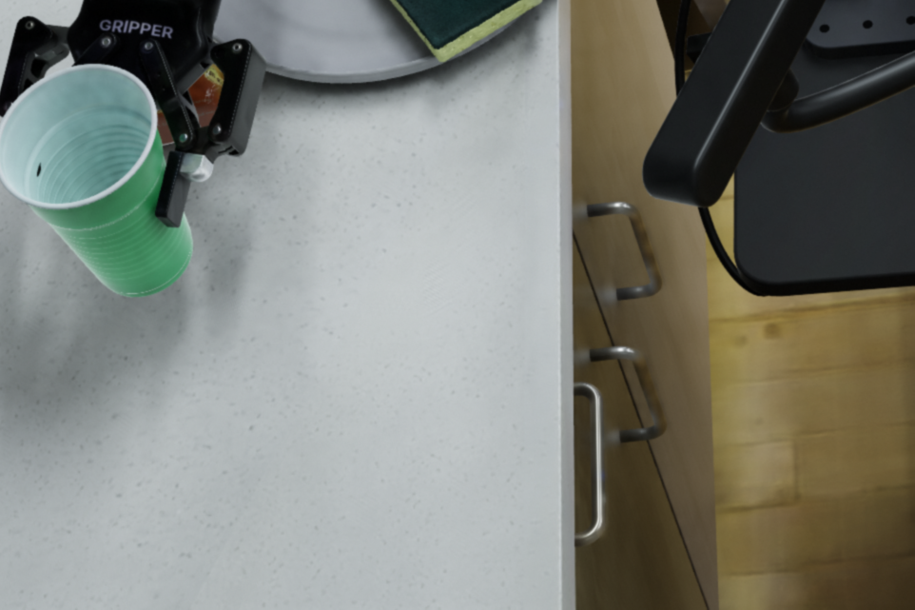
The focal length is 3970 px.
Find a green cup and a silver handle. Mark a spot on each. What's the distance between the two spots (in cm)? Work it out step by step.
Green cup: at (94, 118), depth ~ 216.4 cm
Silver handle: at (599, 477), depth ~ 225.6 cm
Gap across the image ~ 34.7 cm
Depth gap = 225.6 - 216.4 = 9.2 cm
Distance = sqrt(gap across the image**2 + depth gap**2) = sqrt(34.7**2 + 9.2**2) = 35.9 cm
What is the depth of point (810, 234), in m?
2.271
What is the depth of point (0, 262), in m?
2.306
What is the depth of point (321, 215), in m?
2.267
